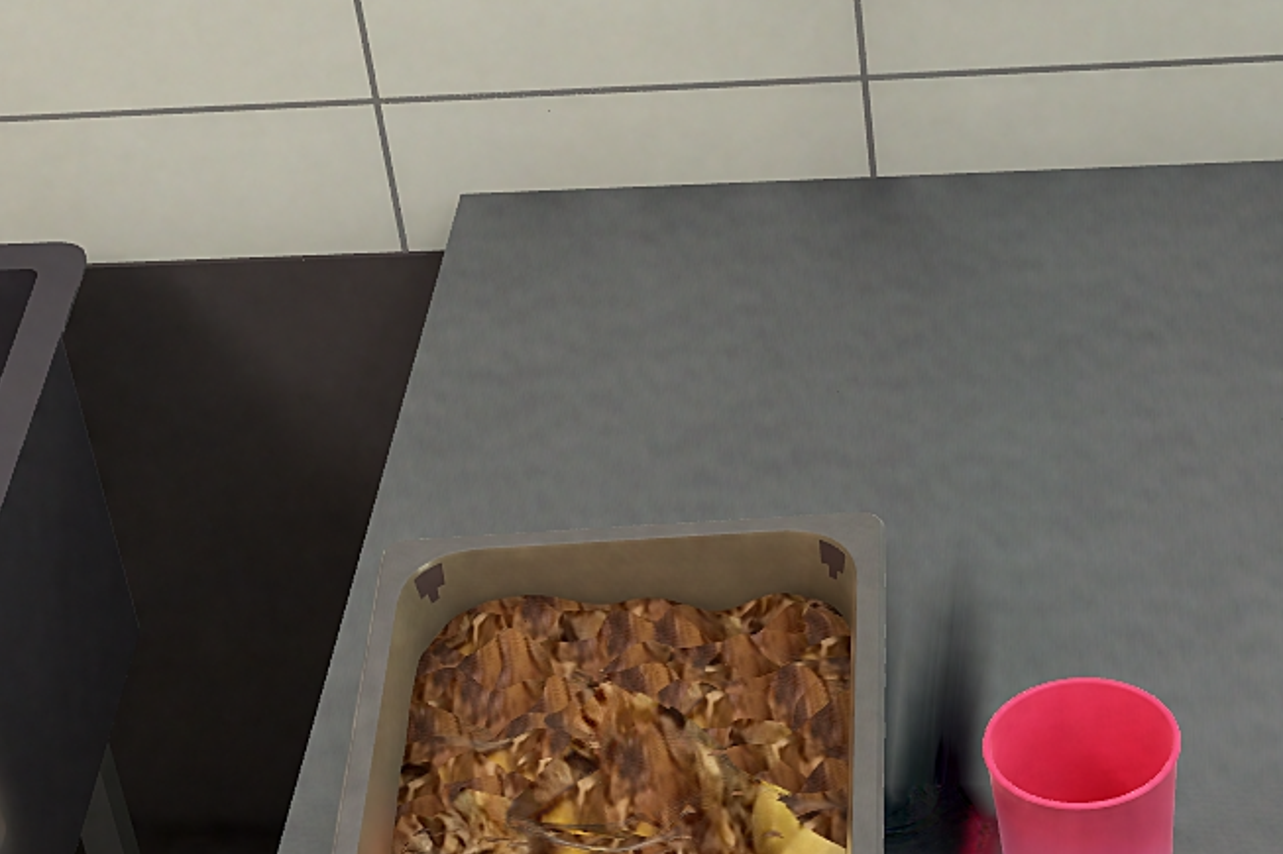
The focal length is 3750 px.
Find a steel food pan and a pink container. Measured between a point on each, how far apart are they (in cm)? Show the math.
Steel food pan: pixel (698, 570), depth ≈ 189.7 cm
Pink container: pixel (1048, 743), depth ≈ 176.0 cm
Difference across the image ≈ 17.4 cm
Depth difference = 189.7 - 176.0 = 13.7 cm
Distance = √(difference across the image² + depth difference²) = √(17.4² + 13.7²) = 22.1 cm
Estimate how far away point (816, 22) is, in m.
2.218
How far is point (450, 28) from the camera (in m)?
2.267
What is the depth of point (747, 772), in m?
1.797
